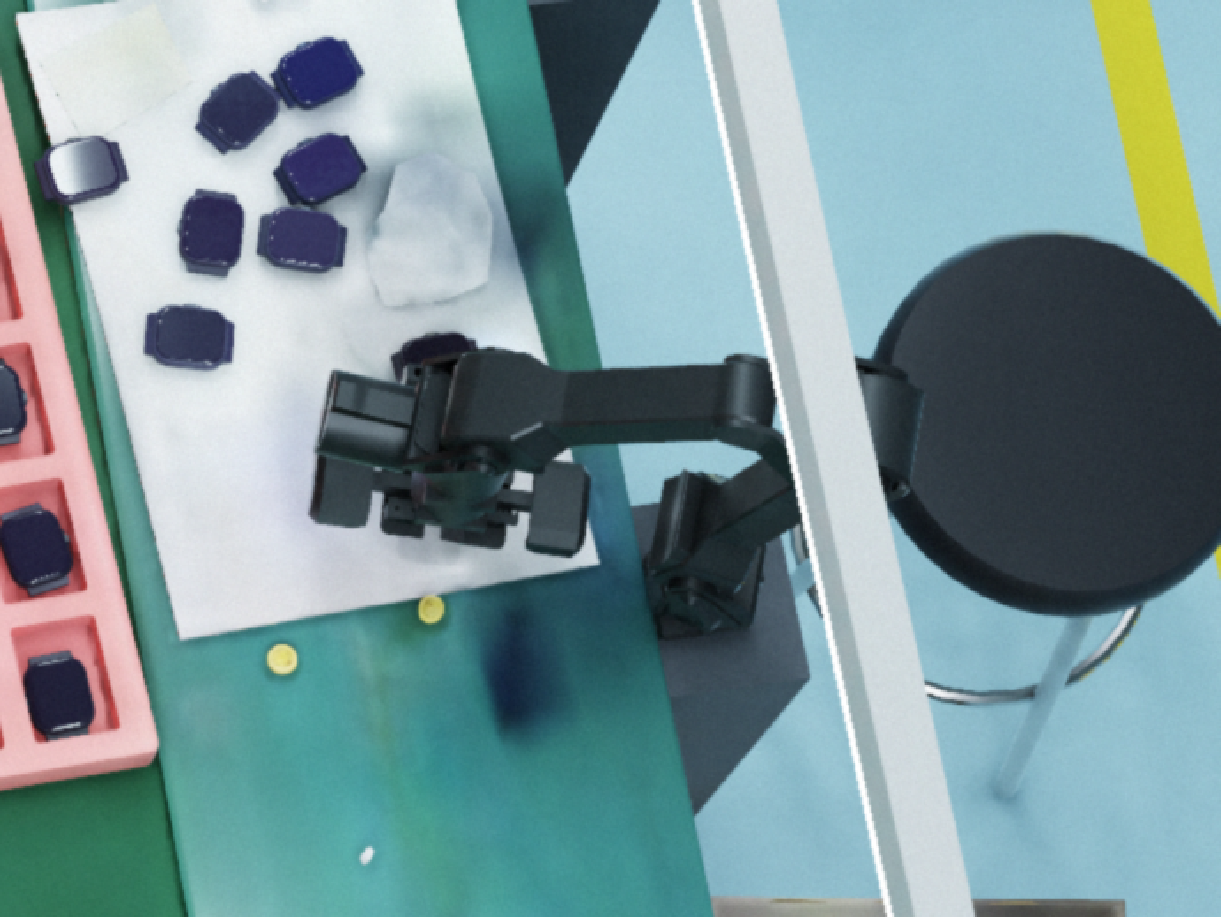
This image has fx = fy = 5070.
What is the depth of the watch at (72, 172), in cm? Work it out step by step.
Actual size: about 6.1 cm
Edge pixels: (39, 182), (122, 157)
Size in pixels = sqrt((122 - 39)^2 + (182 - 157)^2) = 87 px
Depth = focal length * actual size / size in pixels = 5070 * 6.1 / 87 = 355.5 cm
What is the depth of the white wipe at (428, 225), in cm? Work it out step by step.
Actual size: about 10.8 cm
Edge pixels: (421, 156), (436, 300)
Size in pixels = sqrt((436 - 421)^2 + (300 - 156)^2) = 145 px
Depth = focal length * actual size / size in pixels = 5070 * 10.8 / 145 = 377.6 cm
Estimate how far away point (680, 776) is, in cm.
348.6
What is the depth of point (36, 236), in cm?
350.6
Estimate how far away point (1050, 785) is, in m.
4.318
